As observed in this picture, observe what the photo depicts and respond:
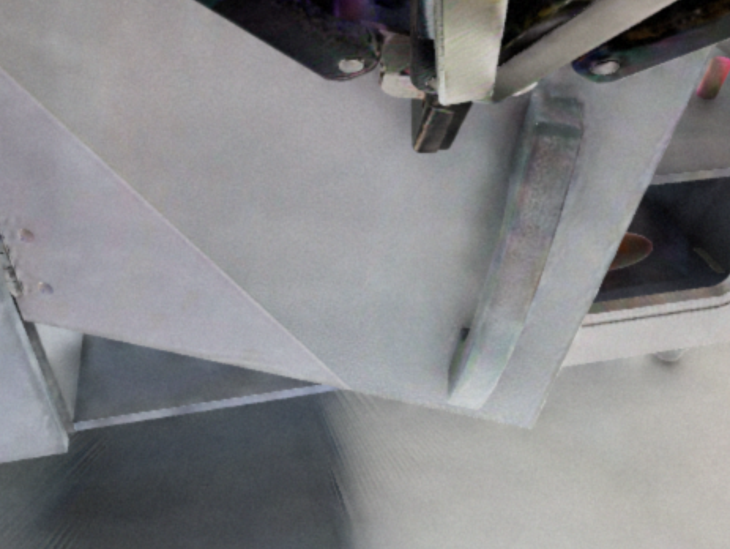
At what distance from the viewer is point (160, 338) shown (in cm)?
27.7

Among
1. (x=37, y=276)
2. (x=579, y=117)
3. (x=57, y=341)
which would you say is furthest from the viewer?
(x=57, y=341)

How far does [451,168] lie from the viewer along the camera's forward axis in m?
0.19

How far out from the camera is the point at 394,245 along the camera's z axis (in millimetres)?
216

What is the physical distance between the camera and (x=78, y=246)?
0.797 ft

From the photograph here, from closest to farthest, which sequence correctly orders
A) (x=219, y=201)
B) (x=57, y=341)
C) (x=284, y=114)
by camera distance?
(x=284, y=114)
(x=219, y=201)
(x=57, y=341)

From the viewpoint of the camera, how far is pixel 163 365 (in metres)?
0.40

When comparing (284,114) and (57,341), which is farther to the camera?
(57,341)

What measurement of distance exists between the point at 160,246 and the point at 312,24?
6.08 inches

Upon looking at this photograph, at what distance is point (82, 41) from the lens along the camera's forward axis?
177mm

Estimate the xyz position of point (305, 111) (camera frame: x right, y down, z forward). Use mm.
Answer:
(-19, -50, 183)

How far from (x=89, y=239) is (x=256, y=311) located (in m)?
0.07

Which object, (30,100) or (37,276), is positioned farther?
(37,276)

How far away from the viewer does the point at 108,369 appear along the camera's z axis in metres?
0.39

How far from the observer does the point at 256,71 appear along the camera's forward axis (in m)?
0.18

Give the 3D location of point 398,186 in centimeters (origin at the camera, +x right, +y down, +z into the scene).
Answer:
(1.0, -2.9, 19.8)

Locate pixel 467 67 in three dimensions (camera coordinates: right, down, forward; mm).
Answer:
(17, -36, 104)

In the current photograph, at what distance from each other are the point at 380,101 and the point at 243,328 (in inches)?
4.94

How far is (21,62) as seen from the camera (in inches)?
7.30

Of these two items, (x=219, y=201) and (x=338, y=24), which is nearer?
(x=338, y=24)

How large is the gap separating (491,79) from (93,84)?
0.450 ft

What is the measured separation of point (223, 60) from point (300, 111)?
2.8 cm

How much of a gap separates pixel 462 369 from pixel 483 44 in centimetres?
13.8
